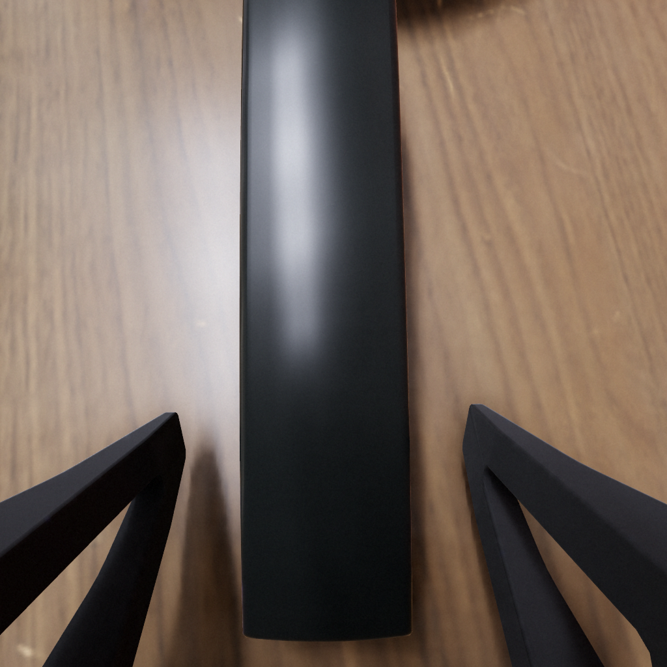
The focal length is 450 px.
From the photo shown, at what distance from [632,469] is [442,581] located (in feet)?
0.196

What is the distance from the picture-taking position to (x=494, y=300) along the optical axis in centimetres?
13.1

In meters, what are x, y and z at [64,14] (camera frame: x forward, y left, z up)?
(0.149, 0.089, 0.105)

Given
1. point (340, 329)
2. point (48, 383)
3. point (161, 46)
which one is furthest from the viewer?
point (161, 46)

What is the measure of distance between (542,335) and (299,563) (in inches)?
3.61

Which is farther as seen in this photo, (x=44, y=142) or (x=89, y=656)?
(x=44, y=142)

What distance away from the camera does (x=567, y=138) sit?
0.140 meters

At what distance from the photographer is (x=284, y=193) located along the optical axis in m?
0.078

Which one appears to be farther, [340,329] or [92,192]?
[92,192]

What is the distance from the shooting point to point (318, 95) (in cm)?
7.9

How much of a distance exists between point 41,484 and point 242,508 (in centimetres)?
3.2

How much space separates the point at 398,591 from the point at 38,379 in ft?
0.361

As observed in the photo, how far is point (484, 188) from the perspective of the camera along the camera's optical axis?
0.137 meters

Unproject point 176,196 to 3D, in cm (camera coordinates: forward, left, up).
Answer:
(13.7, 4.8, 4.2)

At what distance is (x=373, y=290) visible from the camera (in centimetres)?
7.8

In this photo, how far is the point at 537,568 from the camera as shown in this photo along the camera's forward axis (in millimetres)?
85

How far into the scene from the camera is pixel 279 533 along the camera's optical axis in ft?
0.259
